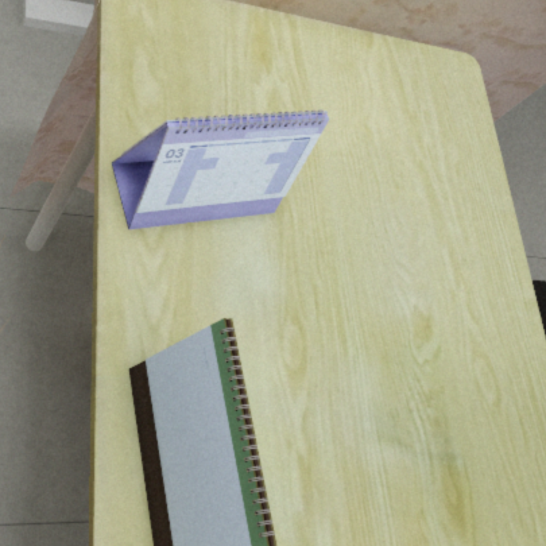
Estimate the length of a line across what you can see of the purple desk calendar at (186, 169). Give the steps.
True size ≈ 22.2 cm
Edge pixels: (114, 178), (308, 155)
Size in pixels = √((308 - 114)² + (178 - 155)²) = 195 px
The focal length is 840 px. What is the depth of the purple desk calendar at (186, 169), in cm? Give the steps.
Distance = focal length × true size / size in pixels = 840 × 22.2 / 195 = 95.6 cm
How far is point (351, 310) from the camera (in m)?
1.00
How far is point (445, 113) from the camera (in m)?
1.21
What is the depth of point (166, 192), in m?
0.91
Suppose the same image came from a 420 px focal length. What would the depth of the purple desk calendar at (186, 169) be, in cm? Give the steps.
Distance = focal length × true size / size in pixels = 420 × 22.2 / 195 = 47.8 cm
